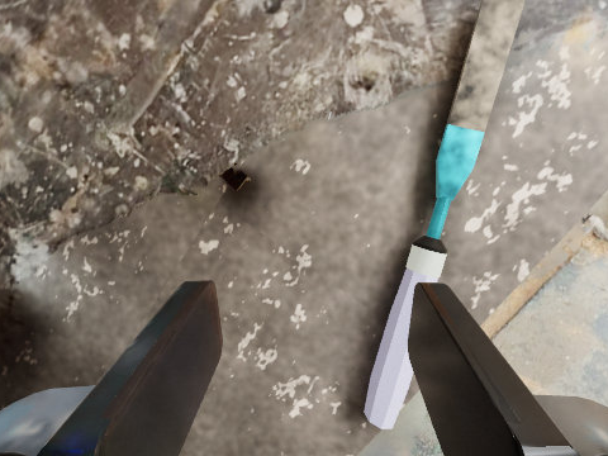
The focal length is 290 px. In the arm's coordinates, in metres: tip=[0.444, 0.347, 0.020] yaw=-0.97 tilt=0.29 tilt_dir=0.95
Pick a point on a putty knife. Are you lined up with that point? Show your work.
Putty knife: pixel (497, 41)
Where the gripper would land: (335, 243)
Gap right in the image ≈ 0.085 m
Gap up in the image ≈ 0.112 m
Image right, in the arm's axes = (cos(yaw), sin(yaw)) = (cos(-0.97), sin(-0.97)) = (0.565, -0.825)
Image up, in the arm's axes = (-sin(yaw), cos(yaw)) = (0.825, 0.565)
Move = gap right * image right + gap up * image up = 0.085 * (0.565, -0.825) + 0.112 * (0.825, 0.565) = (0.140, -0.007) m
New position = tip + move = (0.444, 0.347) + (0.140, -0.007) = (0.584, 0.340) m
Length of the move = sqrt(0.140^2 + (-0.007)^2) = 0.140 m
Lined up (within 0.02 m)? 0.140 >= 0.02, so no
